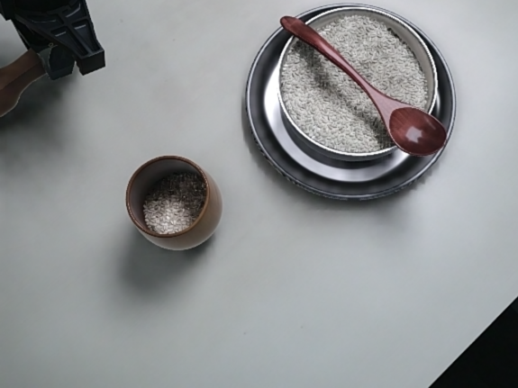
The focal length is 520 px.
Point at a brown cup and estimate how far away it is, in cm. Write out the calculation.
Location: (166, 196)
Endpoints: (139, 167), (208, 237)
Size in pixels = √((208 - 139)² + (237 - 167)²) = 98 px
Physical size ≈ 8.1 cm
Depth = focal length × physical size / size in pixels = 520 × 8.1 / 98 = 43.0 cm
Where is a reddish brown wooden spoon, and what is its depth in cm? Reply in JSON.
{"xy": [415, 124], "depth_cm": 42.5}
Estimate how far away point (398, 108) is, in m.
0.424
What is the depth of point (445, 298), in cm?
46.0
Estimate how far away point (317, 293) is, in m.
0.461
